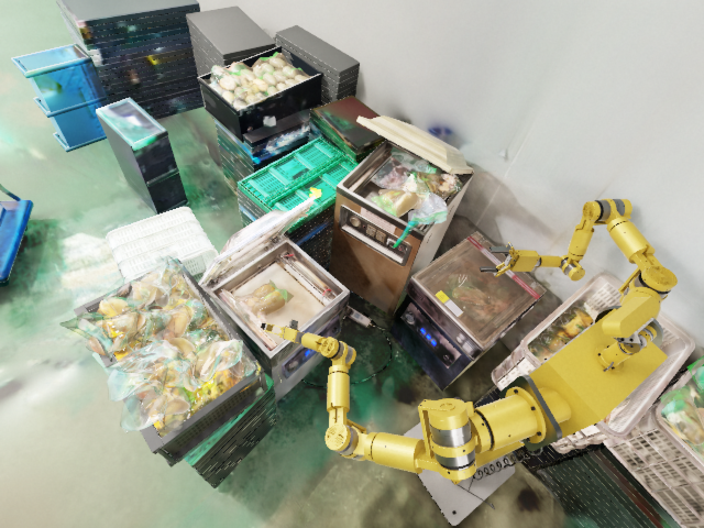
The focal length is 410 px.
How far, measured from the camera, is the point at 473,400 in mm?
2247

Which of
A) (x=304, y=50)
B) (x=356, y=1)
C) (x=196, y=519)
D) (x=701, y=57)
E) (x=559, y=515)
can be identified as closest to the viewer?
(x=701, y=57)

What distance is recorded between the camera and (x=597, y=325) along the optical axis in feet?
3.633

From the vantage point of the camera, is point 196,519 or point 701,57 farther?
point 196,519

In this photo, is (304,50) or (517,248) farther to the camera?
(304,50)

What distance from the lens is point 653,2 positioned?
4.037ft

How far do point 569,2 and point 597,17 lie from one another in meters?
0.118

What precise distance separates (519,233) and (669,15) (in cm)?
100.9

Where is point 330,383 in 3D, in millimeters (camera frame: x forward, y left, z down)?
(1221, 65, 360)

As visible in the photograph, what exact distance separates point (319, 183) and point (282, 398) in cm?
115.1

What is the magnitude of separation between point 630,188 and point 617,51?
1.579 feet

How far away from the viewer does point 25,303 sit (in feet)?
7.463

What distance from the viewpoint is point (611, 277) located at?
1683 millimetres

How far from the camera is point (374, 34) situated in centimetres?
227.2

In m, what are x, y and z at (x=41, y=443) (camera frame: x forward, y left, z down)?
(1.884, 1.445, 0.836)

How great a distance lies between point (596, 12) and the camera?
1362 mm

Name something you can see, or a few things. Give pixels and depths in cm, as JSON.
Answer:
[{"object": "dark crate", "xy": [151, 162], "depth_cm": 242.4}, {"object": "sealed produce packet", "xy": [267, 299], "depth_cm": 171.0}, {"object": "vacuum sealer", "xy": [438, 333], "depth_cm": 193.3}]

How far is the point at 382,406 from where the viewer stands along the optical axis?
217.0cm
